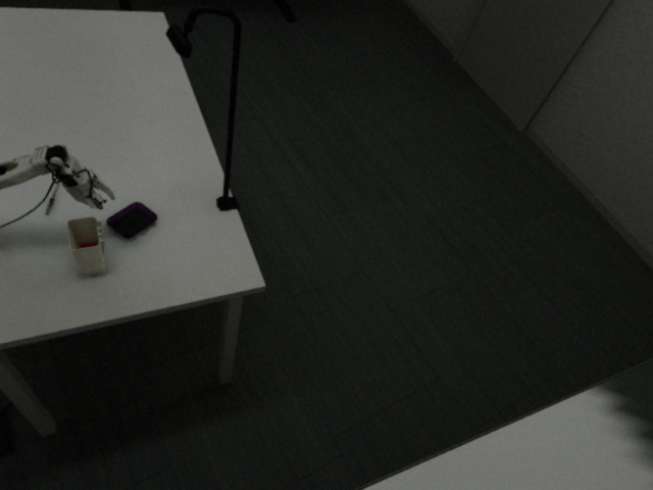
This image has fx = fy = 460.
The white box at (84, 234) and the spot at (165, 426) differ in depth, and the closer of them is the white box at (84, 234).
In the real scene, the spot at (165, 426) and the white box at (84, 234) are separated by 82 cm, point to point.
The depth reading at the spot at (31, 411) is 131 cm.
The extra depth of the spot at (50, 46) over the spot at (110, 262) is 47 cm.
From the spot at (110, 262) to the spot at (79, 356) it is 76 cm.
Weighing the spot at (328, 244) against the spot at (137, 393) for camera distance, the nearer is the spot at (137, 393).
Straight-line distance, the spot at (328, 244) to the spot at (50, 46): 137 cm.
